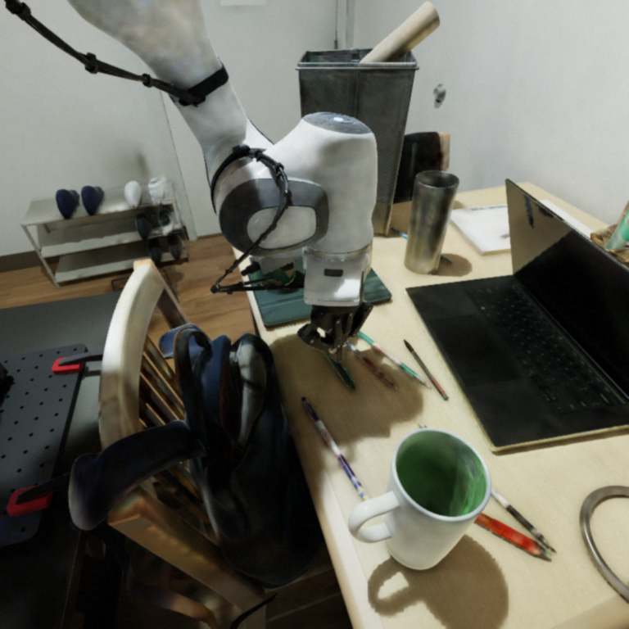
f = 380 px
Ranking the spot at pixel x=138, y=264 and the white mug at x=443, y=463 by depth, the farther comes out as the spot at pixel x=138, y=264.
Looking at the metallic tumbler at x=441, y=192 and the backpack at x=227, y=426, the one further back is the metallic tumbler.
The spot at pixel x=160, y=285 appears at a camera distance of 694 mm.
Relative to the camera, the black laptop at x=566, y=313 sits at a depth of 626 mm.
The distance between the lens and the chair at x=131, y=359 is 556 mm.
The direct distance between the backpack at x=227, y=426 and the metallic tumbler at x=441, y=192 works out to 529 mm.
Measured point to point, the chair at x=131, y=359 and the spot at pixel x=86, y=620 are 821 mm apart.
